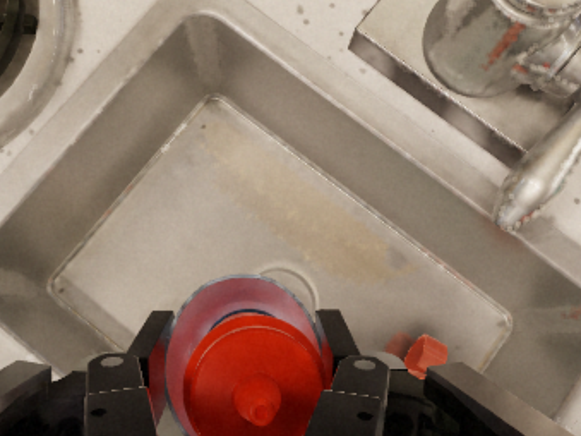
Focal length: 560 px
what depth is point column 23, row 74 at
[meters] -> It's roughly 0.226 meters from the lens.
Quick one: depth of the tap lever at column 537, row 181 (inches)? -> It's roughly 8.2 inches from the lens.
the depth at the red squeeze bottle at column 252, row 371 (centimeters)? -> 12.5 centimeters or so.
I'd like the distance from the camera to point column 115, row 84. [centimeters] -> I'd estimate 23.9 centimeters.
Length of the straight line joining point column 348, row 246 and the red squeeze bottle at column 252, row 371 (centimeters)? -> Estimated: 18.3 centimeters.
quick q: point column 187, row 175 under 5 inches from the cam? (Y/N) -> N
